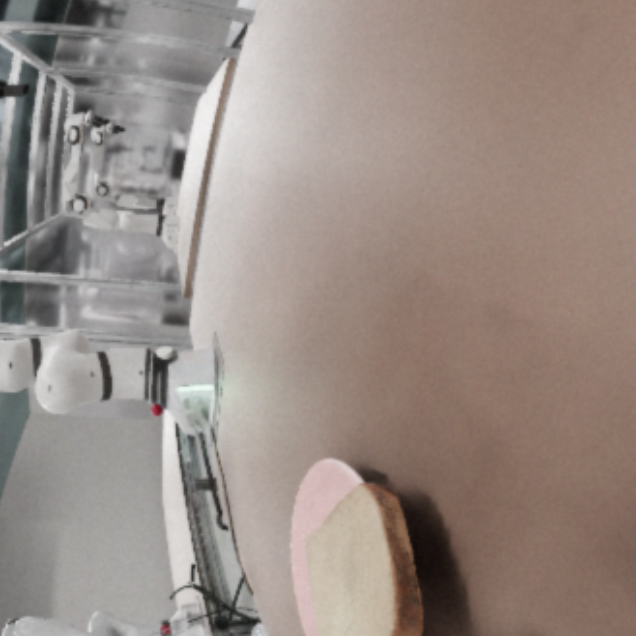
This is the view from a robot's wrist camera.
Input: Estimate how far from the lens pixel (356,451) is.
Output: 34.8 centimetres
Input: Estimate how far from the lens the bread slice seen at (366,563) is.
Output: 22.7 centimetres
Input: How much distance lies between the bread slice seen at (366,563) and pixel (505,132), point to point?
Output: 24.5 centimetres
